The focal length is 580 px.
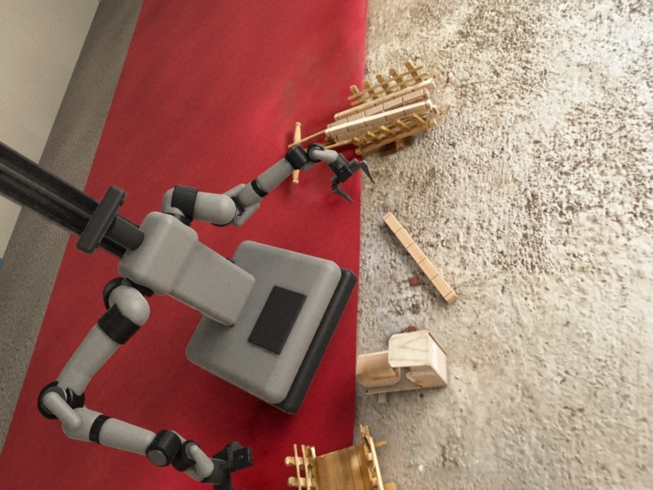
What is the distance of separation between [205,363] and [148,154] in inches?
64.92

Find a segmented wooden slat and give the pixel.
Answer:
(400, 235)

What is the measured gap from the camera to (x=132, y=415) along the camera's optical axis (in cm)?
229.9

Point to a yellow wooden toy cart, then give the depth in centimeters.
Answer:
(344, 475), 162.6 centimeters

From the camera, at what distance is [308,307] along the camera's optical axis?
1.79 m

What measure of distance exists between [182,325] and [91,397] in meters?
0.54

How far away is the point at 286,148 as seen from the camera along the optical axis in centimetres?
253.0

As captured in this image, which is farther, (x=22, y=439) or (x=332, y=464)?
(x=22, y=439)

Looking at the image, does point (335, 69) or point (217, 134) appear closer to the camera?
point (335, 69)

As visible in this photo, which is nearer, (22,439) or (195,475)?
(195,475)

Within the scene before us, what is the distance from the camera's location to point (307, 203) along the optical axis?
2291mm

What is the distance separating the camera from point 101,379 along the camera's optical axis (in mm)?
2515

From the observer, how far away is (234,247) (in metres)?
2.42

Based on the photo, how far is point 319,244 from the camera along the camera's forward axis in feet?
7.07

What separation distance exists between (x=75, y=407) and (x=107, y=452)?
3.351ft

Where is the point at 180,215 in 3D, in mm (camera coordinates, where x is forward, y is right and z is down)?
(1568, -393, -78)

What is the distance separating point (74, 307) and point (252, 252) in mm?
1341

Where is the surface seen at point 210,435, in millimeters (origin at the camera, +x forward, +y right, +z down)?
(2025, -403, 660)

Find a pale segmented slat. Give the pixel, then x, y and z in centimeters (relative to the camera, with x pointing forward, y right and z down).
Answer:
(409, 98), at (208.9, 29.5, -52.3)

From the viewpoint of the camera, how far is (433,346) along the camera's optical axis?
156.1 cm
